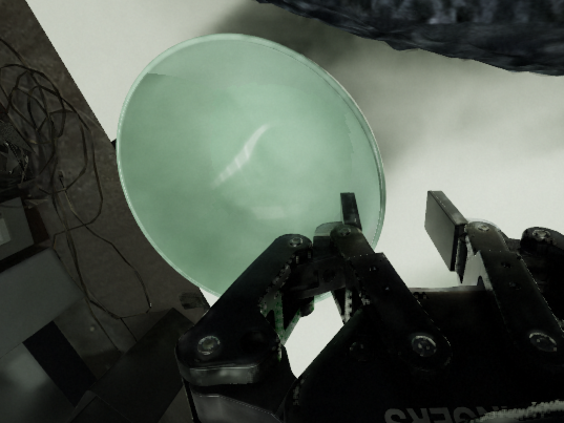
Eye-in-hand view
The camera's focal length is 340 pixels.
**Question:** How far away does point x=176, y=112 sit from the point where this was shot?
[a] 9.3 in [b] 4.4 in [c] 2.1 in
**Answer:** [a] 9.3 in

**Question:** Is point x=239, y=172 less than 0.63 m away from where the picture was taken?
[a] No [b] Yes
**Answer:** [b] Yes

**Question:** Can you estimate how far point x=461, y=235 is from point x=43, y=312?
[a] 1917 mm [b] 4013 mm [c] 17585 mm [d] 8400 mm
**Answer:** [a] 1917 mm

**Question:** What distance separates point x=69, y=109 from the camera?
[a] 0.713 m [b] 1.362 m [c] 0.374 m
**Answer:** [b] 1.362 m

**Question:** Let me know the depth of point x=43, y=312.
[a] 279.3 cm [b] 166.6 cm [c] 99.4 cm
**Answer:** [b] 166.6 cm

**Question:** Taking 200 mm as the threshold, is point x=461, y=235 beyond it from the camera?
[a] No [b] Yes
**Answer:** [a] No

